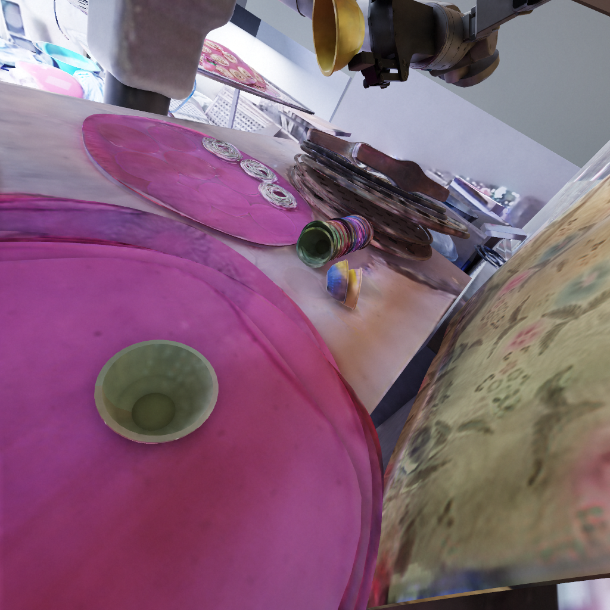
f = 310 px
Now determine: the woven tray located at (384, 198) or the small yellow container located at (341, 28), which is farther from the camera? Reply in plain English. The woven tray is farther.
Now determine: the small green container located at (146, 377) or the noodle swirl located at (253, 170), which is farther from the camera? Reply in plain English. The noodle swirl is farther.
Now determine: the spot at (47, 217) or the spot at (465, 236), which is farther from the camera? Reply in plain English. The spot at (465, 236) is farther.
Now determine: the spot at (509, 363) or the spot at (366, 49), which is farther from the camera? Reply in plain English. The spot at (366, 49) is farther.
